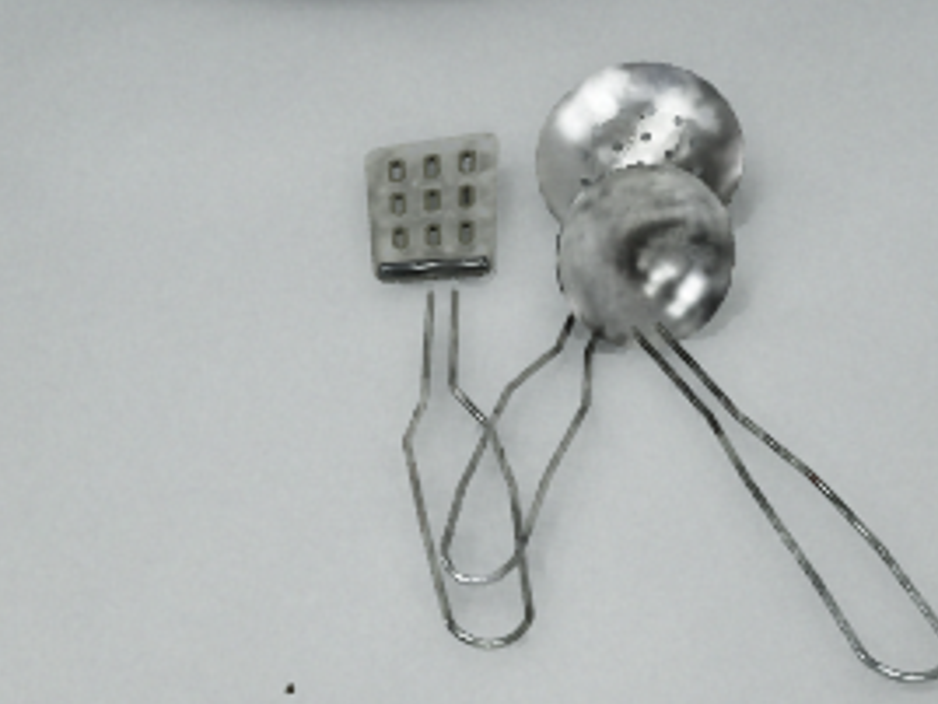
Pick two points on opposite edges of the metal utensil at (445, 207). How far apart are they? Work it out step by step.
Real span ≈ 2.9 cm
Edges: (367, 212), (496, 204)
Span in the image = √((496 - 367)² + (212 - 204)²) = 129 px
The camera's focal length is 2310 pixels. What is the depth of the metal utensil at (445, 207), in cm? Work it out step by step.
Depth = focal length × real span / span in the image = 2310 × 2.9 / 129 = 51.9 cm
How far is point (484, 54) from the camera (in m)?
0.573
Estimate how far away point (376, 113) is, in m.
0.557
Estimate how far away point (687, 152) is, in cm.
51.4
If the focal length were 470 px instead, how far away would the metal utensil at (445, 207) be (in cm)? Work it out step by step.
Depth = focal length × real span / span in the image = 470 × 2.9 / 129 = 10.6 cm
